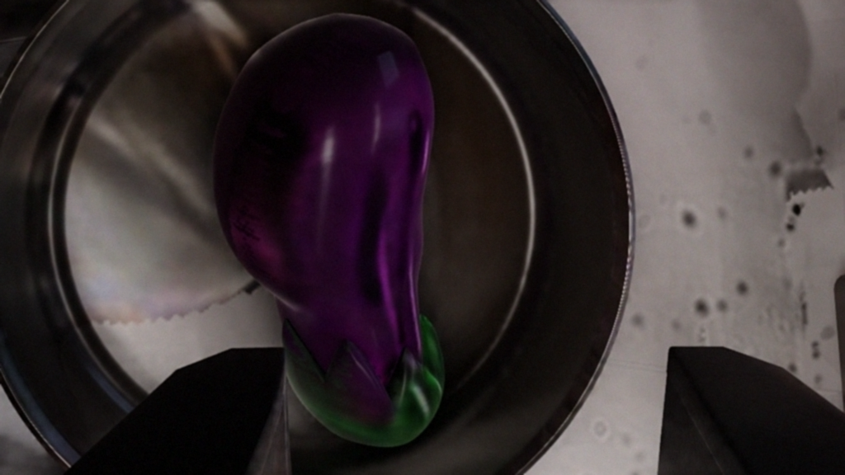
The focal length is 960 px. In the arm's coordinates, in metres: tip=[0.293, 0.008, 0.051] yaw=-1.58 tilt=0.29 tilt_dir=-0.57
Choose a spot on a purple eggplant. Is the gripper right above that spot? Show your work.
Purple eggplant: pixel (287, 153)
Spot straight below the gripper: (421, 354)
Offset right in the image: about -0.021 m
Offset up in the image: about 0.032 m
Image right, in the arm's axes = (cos(yaw), sin(yaw)) = (cos(-1.58), sin(-1.58)) = (-0.009, -1.000)
Image up, in the arm's axes = (-sin(yaw), cos(yaw)) = (1.000, -0.009)
Move = offset right * image right + offset up * image up = -0.021 * (-0.009, -1.000) + 0.032 * (1.000, -0.009) = (0.032, 0.021) m
Target = tip + move = (0.293, 0.008) + (0.032, 0.021) = (0.325, 0.029) m
Length of the move = sqrt(0.032^2 + 0.021^2) = 0.038 m
Lined up (within 0.02 m)? 0.038 >= 0.02, so no
